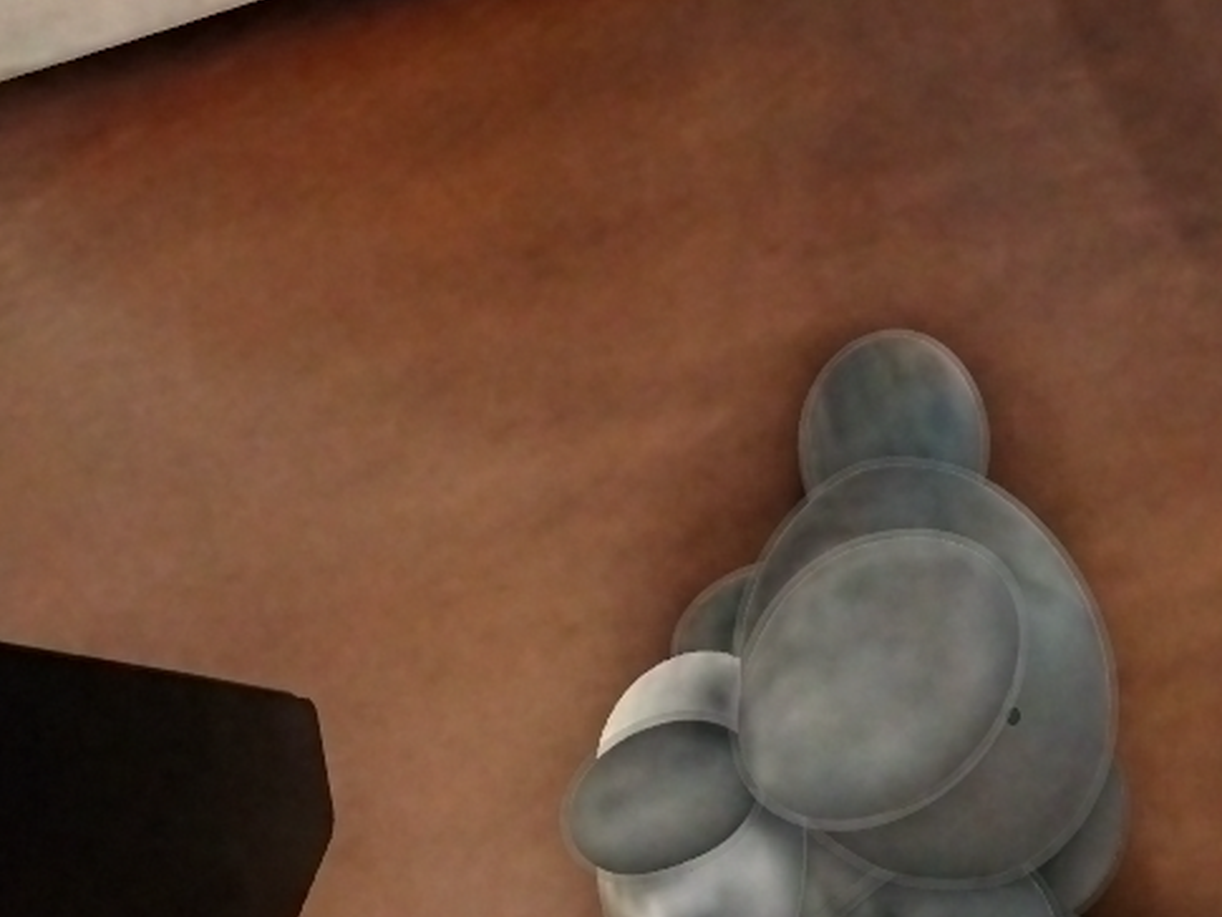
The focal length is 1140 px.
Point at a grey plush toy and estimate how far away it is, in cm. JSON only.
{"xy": [867, 744], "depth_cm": 7.8}
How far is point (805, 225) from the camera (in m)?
0.14
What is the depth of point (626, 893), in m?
0.09
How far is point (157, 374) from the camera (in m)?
0.14
